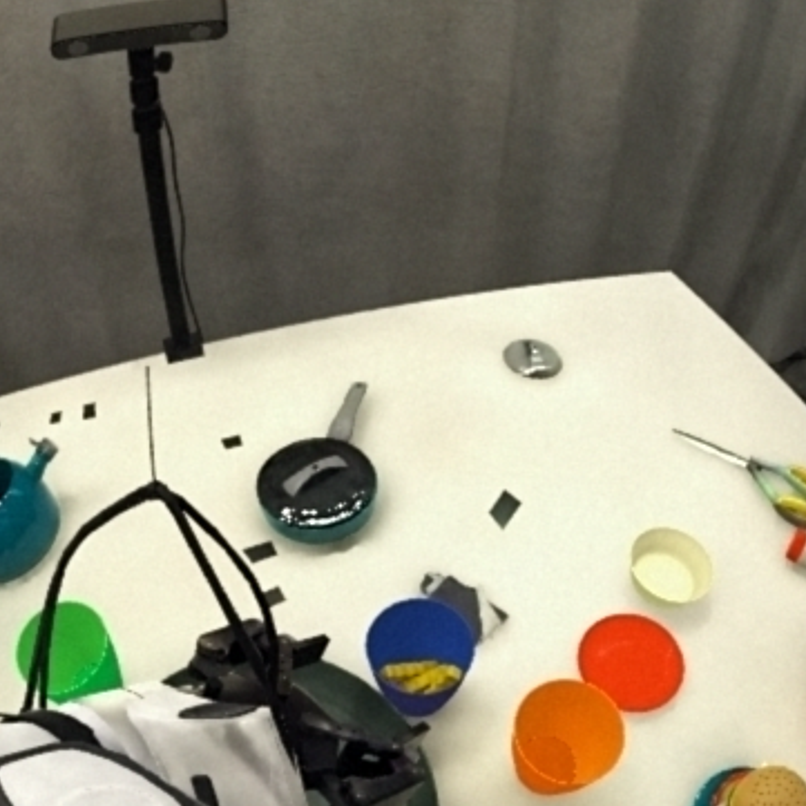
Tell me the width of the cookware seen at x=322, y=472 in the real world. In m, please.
0.111 meters
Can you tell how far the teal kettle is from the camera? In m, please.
0.520 meters
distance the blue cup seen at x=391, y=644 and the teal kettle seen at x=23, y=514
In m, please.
0.360 meters
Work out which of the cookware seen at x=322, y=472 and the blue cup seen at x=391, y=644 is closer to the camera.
the blue cup
